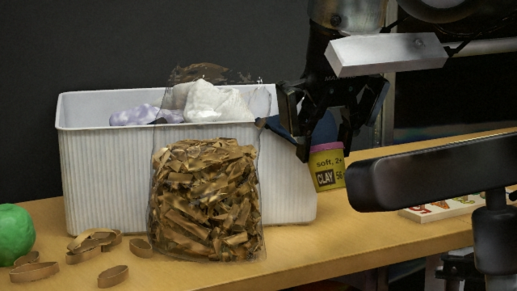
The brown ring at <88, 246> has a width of 28 millimeters.
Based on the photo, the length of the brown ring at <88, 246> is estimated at 68 millimeters.
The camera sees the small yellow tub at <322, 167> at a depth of 1103 millimeters.
